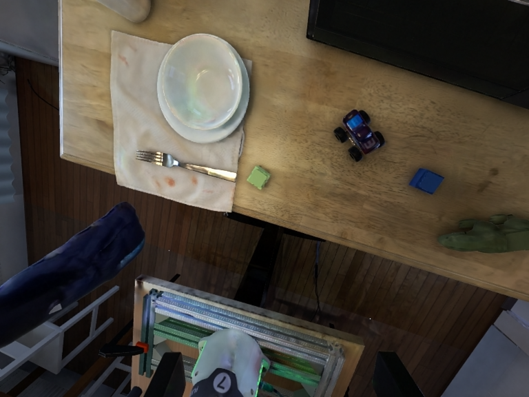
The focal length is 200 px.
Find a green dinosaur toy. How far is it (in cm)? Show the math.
Pixel: (507, 238)
Edges: (483, 220), (483, 252)
Span in pixels = 252 - 220 = 32 px
Real span: about 5.2 cm
Depth = focal length * real span / span in pixels = 200 * 5.2 / 32 = 32.5 cm
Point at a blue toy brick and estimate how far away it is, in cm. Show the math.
Pixel: (426, 182)
Edges: (421, 190), (431, 171)
Span in pixels = sqrt((431 - 421)^2 + (190 - 171)^2) = 21 px
Real span: about 3.3 cm
Depth = focal length * real span / span in pixels = 200 * 3.3 / 21 = 31.4 cm
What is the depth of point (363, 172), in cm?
36.3
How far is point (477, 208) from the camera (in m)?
0.346
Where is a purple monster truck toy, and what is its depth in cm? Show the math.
Pixel: (368, 140)
Edges: (345, 116), (370, 152)
Span in pixels = sqrt((370 - 345)^2 + (152 - 116)^2) = 44 px
Real span: about 7.0 cm
Depth = focal length * real span / span in pixels = 200 * 7.0 / 44 = 31.8 cm
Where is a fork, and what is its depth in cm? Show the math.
Pixel: (168, 158)
Edges: (137, 153), (236, 177)
Span in pixels = sqrt((236 - 137)^2 + (177 - 153)^2) = 102 px
Real span: about 20.0 cm
Depth = focal length * real span / span in pixels = 200 * 20.0 / 102 = 39.2 cm
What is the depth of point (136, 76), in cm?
38.8
